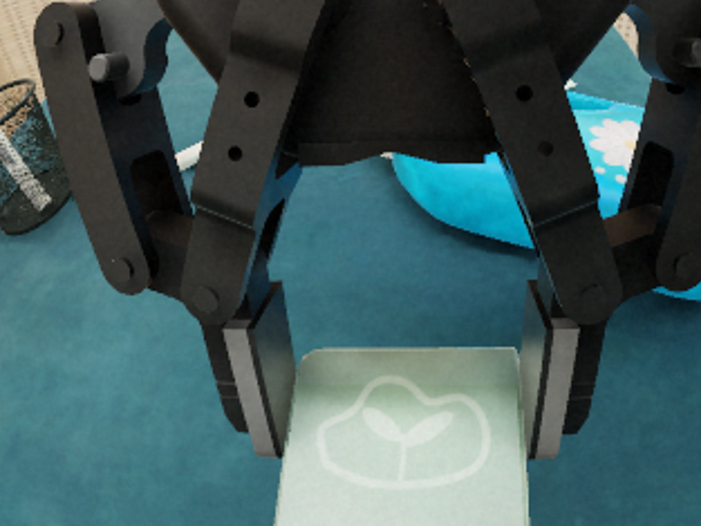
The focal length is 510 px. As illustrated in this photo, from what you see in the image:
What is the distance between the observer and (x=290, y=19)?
6.7 centimetres

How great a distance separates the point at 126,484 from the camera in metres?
0.230

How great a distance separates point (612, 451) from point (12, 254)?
0.443m

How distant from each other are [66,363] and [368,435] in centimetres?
25.4

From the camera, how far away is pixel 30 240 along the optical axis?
372 millimetres

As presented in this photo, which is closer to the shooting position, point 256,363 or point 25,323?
point 256,363

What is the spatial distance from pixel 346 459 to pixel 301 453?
10mm

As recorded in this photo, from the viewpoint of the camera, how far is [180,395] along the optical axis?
10.30 inches

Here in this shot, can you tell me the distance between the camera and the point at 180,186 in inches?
4.40

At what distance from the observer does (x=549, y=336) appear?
9.0 cm

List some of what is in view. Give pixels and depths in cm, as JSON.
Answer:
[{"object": "black mesh pen holder", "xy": [12, 227], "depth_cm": 38.6}]

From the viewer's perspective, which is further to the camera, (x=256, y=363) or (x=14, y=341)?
(x=14, y=341)

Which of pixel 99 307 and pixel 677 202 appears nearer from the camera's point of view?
pixel 677 202

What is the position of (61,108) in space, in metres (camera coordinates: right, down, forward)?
(-0.056, -0.029, 0.085)

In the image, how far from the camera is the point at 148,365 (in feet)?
0.908

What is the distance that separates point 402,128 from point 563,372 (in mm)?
56

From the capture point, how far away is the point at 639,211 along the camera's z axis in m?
0.093

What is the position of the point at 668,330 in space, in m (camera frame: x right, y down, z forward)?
(0.174, 0.038, 0.243)
